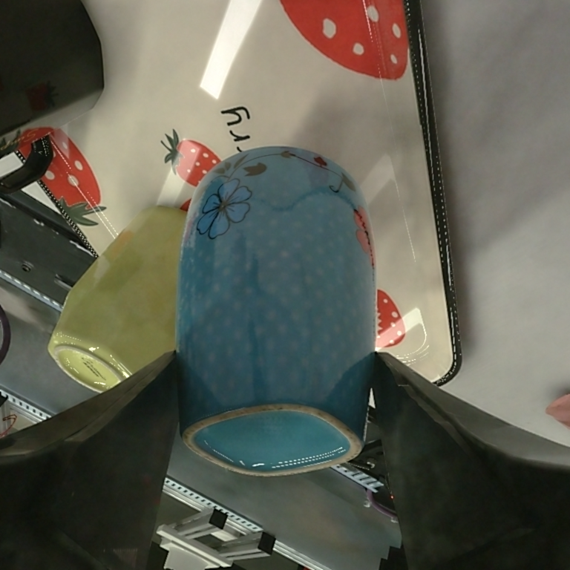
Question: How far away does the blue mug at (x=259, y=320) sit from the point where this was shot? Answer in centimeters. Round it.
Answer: ~12 centimeters

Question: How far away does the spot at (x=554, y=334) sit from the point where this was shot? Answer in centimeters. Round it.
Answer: ~27 centimeters

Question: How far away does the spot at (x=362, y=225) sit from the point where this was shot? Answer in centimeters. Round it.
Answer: ~16 centimeters

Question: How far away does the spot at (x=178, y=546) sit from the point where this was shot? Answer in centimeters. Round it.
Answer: ~93 centimeters

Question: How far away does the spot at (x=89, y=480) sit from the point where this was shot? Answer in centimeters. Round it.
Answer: ~8 centimeters

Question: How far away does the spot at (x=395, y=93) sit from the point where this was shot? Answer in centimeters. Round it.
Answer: ~19 centimeters

